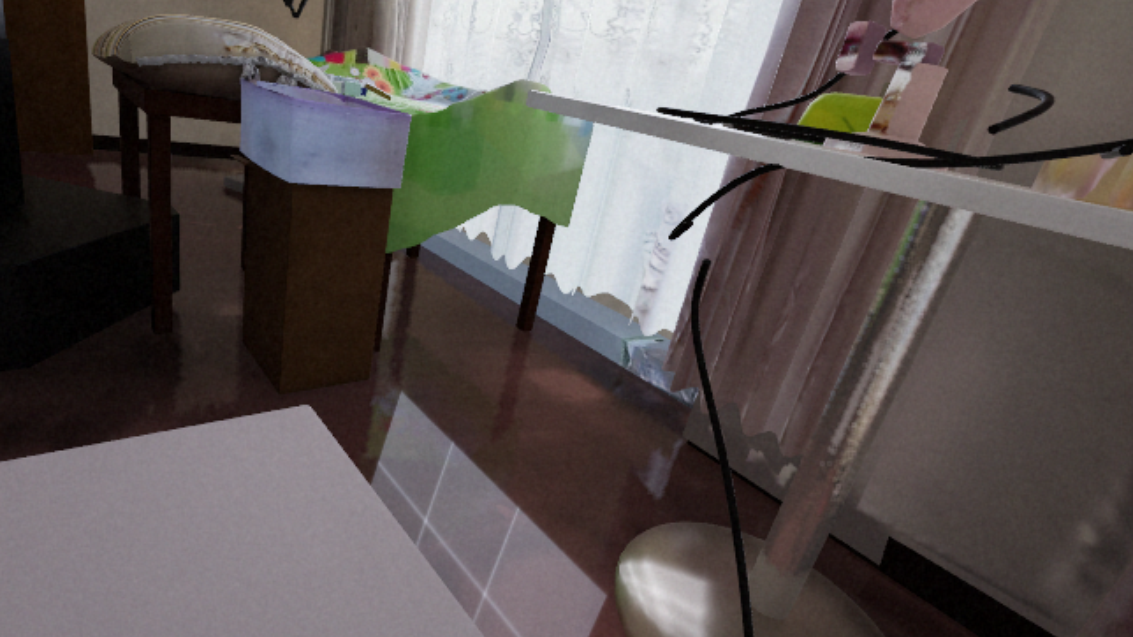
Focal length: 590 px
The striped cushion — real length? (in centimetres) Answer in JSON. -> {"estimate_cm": 52.4}
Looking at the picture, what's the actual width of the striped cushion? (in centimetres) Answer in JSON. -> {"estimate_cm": 15.7}
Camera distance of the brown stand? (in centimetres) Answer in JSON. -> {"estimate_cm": 116.2}
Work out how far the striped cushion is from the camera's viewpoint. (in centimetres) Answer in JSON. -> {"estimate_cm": 120.1}
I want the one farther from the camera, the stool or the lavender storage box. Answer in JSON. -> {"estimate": "stool"}
